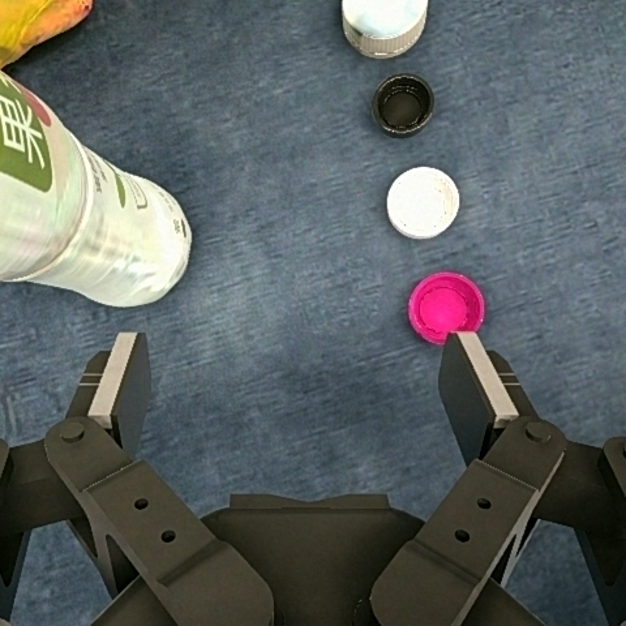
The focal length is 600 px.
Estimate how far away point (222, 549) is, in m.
0.097
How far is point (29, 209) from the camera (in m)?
0.165
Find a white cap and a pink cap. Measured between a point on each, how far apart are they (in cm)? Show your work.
White cap: pixel (420, 197), depth ≈ 29.2 cm
Pink cap: pixel (447, 298), depth ≈ 28.7 cm
Offset in the image plane ≈ 5.0 cm
Depth offset = 29.2 - 28.7 = 0.5 cm
Straight-line distance = √(offset in the image plane² + depth offset²) = √(5.0² + 0.5²) = 5.0 cm
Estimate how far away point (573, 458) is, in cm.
13.1
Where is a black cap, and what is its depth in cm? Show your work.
Pixel: (407, 95)
Edges: (402, 73), (402, 137)
Span in pixels = 137 - 73 = 64 px
Physical span ≈ 3.1 cm
Depth = focal length · physical span / span in pixels = 600 · 3.1 / 64 = 29.1 cm
